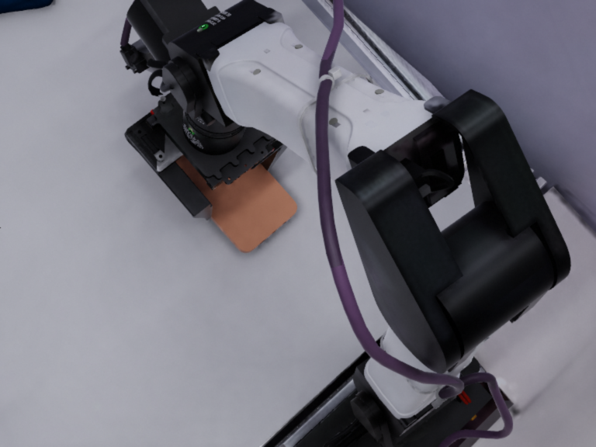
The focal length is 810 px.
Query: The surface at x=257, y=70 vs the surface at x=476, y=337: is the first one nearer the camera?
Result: no
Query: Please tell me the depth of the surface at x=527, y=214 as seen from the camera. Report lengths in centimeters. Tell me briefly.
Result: From the lens, the surface at x=527, y=214 is about 42.5 centimeters away.
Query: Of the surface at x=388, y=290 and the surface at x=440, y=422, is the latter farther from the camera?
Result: yes
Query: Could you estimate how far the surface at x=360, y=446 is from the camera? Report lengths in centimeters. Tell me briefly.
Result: The surface at x=360, y=446 appears at a camera distance of 77.9 centimeters.
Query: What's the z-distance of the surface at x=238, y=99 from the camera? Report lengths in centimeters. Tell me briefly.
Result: The surface at x=238, y=99 sits 53.5 centimeters from the camera.
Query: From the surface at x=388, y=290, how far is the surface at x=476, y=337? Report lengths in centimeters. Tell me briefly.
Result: Between the surface at x=388, y=290 and the surface at x=476, y=337, the distance is 5.2 centimeters.
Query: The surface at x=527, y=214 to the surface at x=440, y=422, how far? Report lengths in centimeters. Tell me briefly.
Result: Taking depth into account, the surface at x=527, y=214 and the surface at x=440, y=422 are 43.1 centimeters apart.
